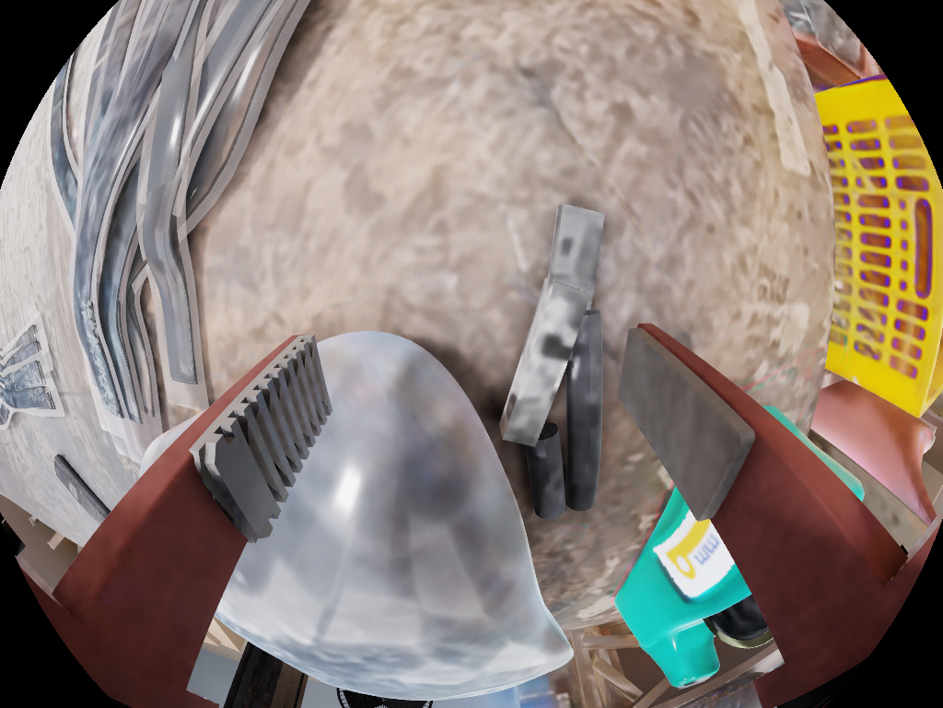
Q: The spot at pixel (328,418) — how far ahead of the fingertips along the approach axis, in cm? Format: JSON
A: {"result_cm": 2.4}
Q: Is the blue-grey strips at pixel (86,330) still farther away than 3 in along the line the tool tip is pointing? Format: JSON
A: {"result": false}
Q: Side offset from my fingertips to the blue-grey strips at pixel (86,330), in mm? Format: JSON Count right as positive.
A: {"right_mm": -247}
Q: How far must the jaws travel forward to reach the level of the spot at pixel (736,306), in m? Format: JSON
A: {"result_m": 0.087}
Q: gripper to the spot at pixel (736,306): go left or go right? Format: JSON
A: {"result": "right"}
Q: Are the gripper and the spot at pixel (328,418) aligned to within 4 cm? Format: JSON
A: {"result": false}
